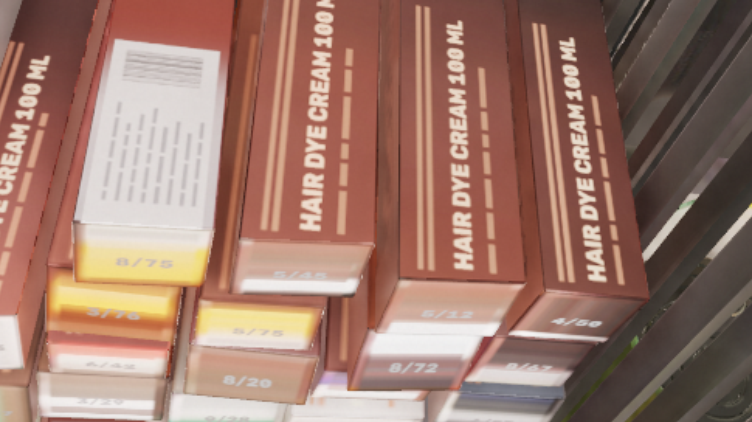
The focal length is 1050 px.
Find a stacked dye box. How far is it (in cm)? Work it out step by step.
Position in the image: (98, 402)
Opposite edges: (37, 374), (168, 385)
Span in the image = √((168 - 37)² + (385 - 374)²) = 131 px
True span ≈ 4.5 cm
Depth = focal length · true span / span in the image = 1050 · 4.5 / 131 = 36.1 cm
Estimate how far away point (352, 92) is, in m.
0.348
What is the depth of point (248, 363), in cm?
36.3
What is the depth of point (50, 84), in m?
0.384
